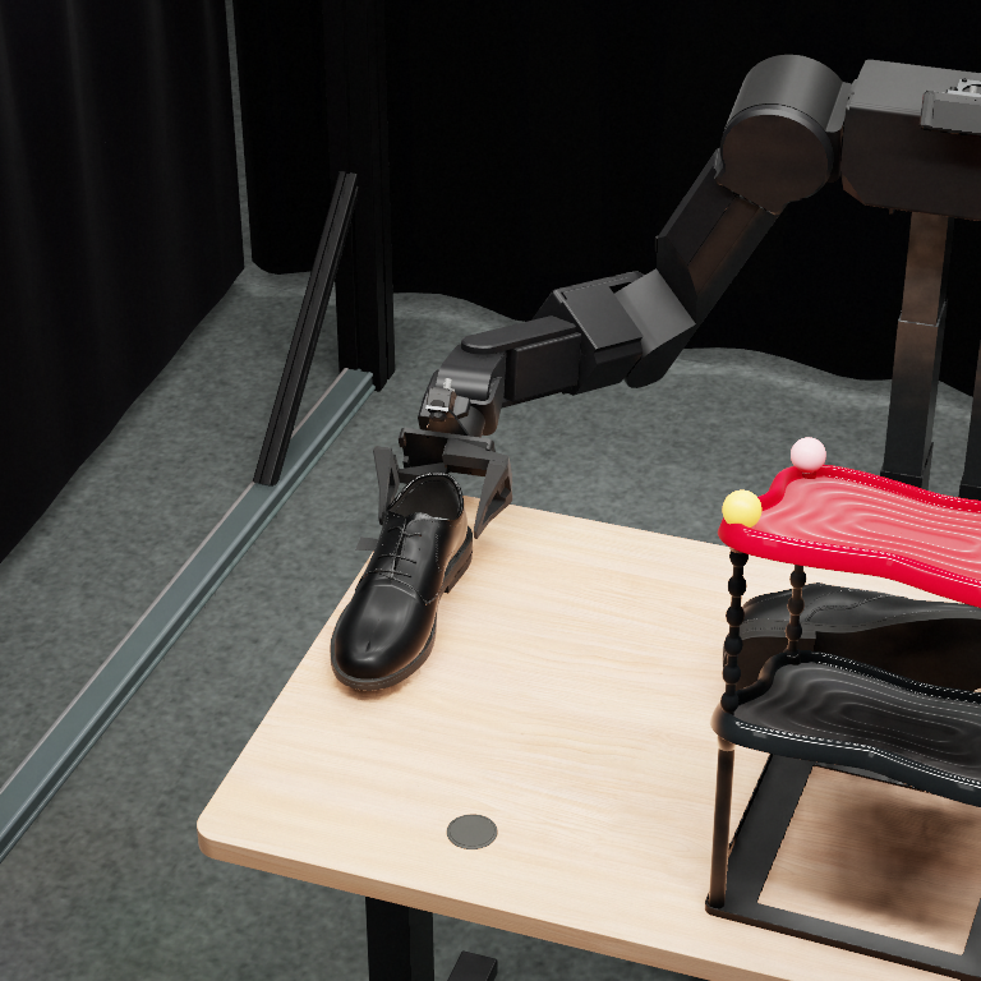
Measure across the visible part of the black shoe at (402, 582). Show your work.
Real size ~ 8.2 cm
Opposite edges: (366, 566), (440, 599)
Apparent size = sqrt((440 - 366)**2 + (599 - 566)**2) = 81 px
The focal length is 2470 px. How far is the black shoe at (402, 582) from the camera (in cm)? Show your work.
Depth = focal length * real size / apparent size = 2470 * 8.2 / 81 = 250.0 cm
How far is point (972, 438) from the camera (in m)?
2.86
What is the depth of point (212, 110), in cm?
418.3
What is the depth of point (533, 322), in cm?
278.6
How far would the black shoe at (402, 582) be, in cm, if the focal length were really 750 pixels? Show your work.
Depth = focal length * real size / apparent size = 750 * 8.2 / 81 = 75.9 cm
